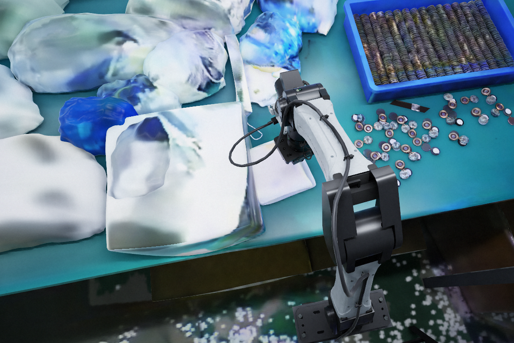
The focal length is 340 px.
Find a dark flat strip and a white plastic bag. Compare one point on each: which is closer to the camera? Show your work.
Dark flat strip: pixel (423, 110), depth ≈ 95.7 cm
White plastic bag: pixel (202, 206), depth ≈ 76.9 cm
Compare the depths: 76.9 < 95.7
Answer: white plastic bag
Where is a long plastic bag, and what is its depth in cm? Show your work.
Pixel: (113, 39)
Edge pixels: (8, 57), (156, 46)
Apparent size = sqrt((156 - 8)^2 + (57 - 46)^2) = 148 px
Real size ≈ 38.4 cm
Depth = focal length * real size / apparent size = 340 * 38.4 / 148 = 88.2 cm
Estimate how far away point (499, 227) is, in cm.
120.8
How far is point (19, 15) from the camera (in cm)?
92.5
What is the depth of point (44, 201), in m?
0.75
